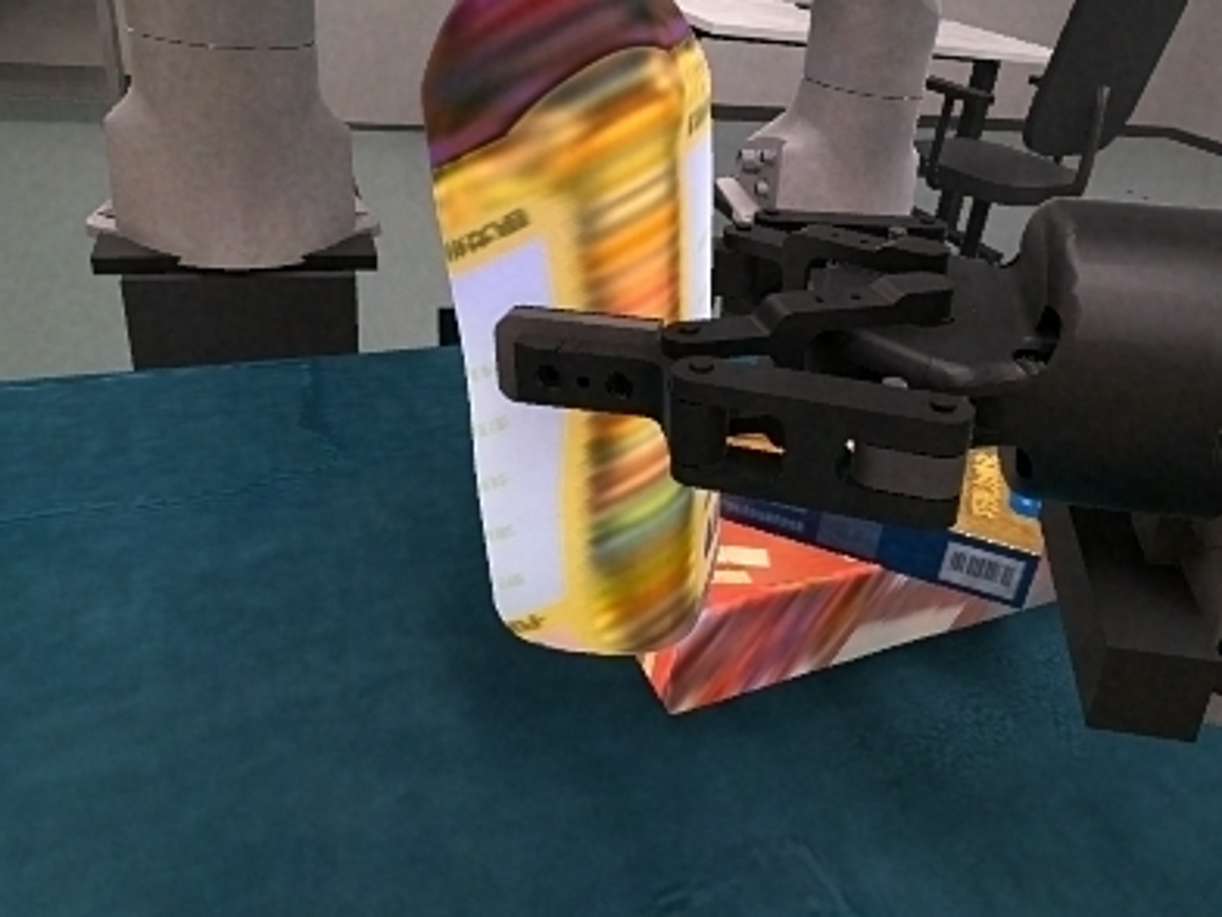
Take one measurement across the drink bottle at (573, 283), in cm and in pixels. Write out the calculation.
Actual size ~ 6.2 cm
Opposite edges: (452, 286), (709, 280)
Size in pixels = sqrt((709 - 452)**2 + (286 - 280)**2) = 257 px
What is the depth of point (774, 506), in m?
0.38
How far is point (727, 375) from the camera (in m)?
0.18
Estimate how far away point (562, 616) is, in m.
0.25
